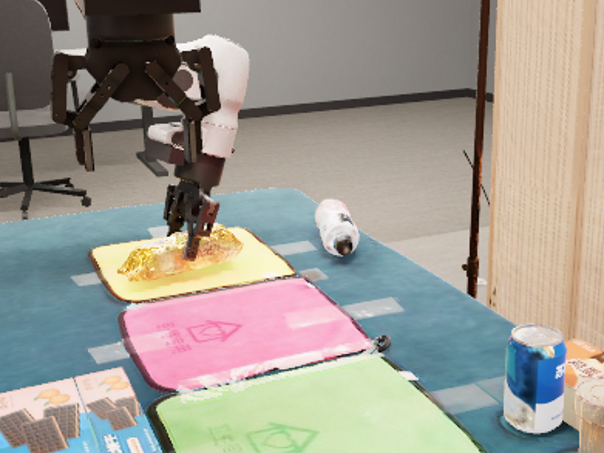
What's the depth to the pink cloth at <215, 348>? around 43.1 in
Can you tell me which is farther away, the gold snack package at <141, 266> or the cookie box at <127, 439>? the gold snack package
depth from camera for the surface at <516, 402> around 34.3 in
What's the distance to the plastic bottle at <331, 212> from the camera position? around 58.2 in
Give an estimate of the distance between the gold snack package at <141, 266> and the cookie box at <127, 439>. around 20.3 in
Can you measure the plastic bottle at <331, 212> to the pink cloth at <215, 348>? around 17.9 in
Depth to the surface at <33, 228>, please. around 65.1 in
